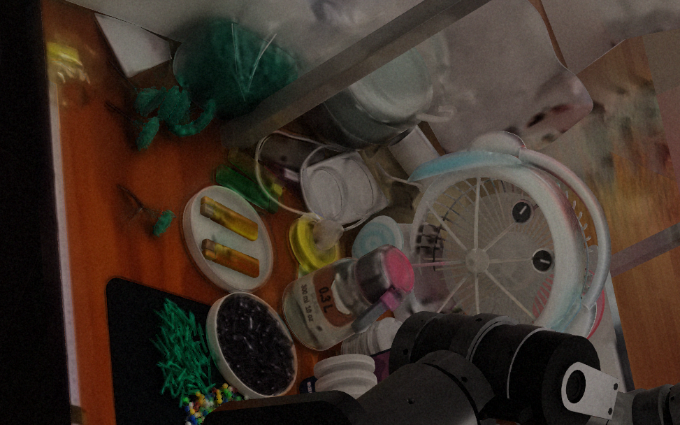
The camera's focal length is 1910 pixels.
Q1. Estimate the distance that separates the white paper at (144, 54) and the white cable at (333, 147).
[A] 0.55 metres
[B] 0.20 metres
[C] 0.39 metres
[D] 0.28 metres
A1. D

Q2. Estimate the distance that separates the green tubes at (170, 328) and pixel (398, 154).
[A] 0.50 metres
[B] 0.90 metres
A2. A

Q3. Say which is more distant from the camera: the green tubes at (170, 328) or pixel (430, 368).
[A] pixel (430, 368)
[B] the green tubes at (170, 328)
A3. B

